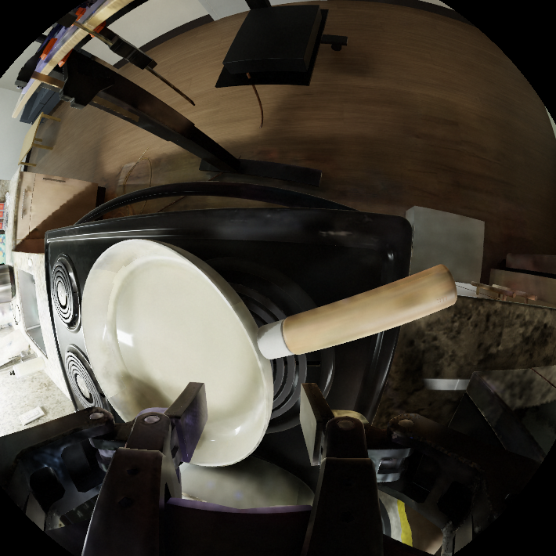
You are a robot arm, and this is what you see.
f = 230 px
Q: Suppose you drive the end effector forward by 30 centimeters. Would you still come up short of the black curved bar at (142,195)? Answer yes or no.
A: no
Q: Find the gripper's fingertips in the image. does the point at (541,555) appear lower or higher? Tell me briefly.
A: The point at (541,555) is lower in the image.
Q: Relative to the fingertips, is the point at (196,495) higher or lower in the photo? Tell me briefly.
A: In the photo, the point at (196,495) appears lower than the fingertips.
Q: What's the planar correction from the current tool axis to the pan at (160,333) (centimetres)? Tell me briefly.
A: 12.4 centimeters left and 0.2 centimeters up.
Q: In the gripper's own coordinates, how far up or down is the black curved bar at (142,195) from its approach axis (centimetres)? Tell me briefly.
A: 22.7 centimeters up in the wrist view.
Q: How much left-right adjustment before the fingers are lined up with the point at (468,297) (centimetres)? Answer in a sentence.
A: It's 26.7 centimeters right.
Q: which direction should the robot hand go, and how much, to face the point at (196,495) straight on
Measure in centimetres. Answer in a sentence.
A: Correction is 6.8 centimeters left and 16.9 centimeters down.
